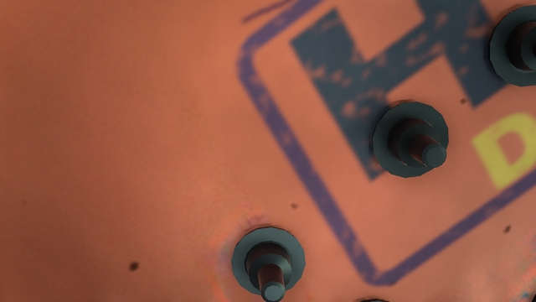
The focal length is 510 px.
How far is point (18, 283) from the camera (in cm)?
9.6
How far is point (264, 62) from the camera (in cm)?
8.9
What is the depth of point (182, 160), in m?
0.093
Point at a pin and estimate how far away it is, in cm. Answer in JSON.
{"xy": [255, 264], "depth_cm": 9.2}
